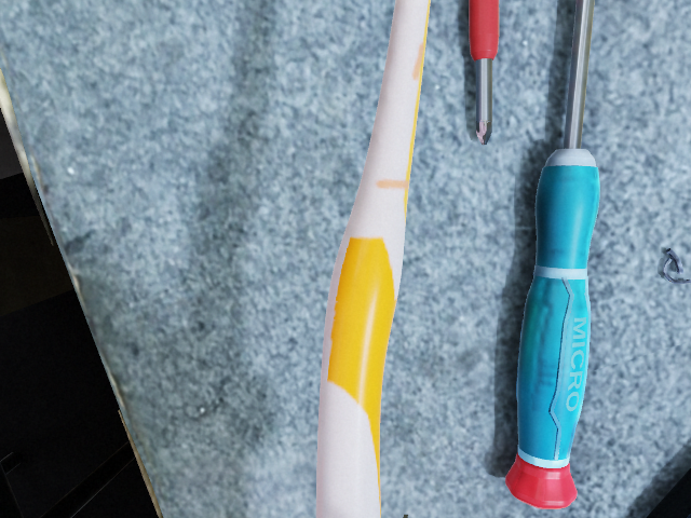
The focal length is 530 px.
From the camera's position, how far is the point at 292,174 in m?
0.13

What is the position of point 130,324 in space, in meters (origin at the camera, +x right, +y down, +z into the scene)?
(-0.053, 0.016, 0.132)

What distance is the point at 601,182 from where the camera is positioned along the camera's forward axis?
129 mm

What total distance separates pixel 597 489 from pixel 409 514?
5.0 cm

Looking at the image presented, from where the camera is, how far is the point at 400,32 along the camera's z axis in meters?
0.08

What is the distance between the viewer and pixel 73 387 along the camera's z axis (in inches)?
35.32

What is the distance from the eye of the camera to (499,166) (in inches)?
5.05

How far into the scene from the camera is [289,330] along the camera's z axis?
0.13m

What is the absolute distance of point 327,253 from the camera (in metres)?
0.13

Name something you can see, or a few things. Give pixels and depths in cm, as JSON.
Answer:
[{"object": "thin red screwdriver", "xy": [481, 23], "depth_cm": 11.8}, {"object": "teal screwdriver", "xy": [568, 336], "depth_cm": 12.0}]

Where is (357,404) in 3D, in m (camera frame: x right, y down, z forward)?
(0.002, 0.022, 0.081)

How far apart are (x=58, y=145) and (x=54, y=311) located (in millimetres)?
867

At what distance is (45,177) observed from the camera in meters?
0.13

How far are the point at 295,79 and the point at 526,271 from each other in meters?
0.07

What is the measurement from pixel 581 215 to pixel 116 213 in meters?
0.11
